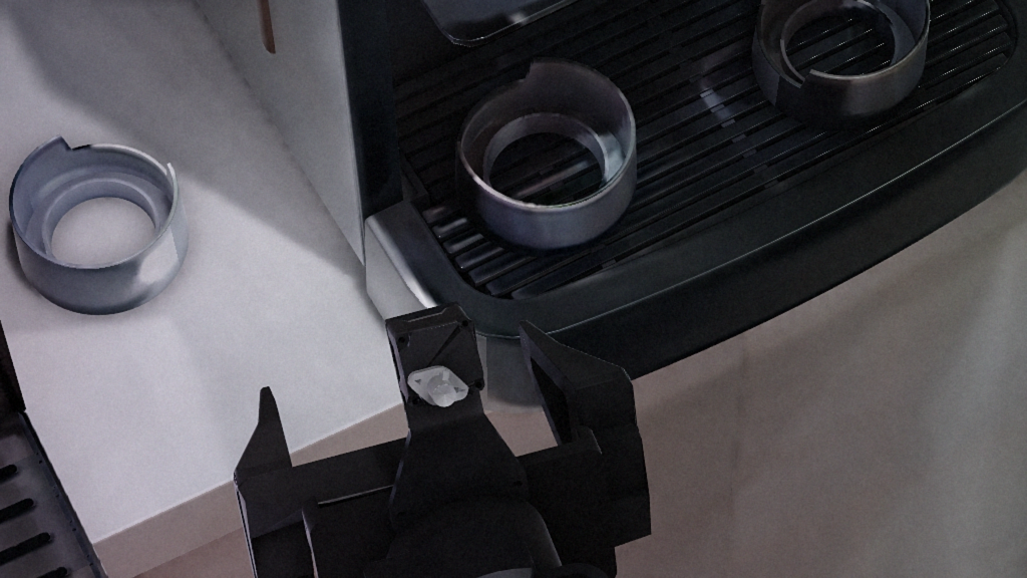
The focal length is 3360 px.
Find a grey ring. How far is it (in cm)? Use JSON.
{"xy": [69, 175], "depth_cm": 143.1}
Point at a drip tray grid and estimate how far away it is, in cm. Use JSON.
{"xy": [487, 81], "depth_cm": 139.1}
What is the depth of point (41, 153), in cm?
140.6
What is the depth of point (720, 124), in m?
1.380
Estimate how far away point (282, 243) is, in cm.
142.1
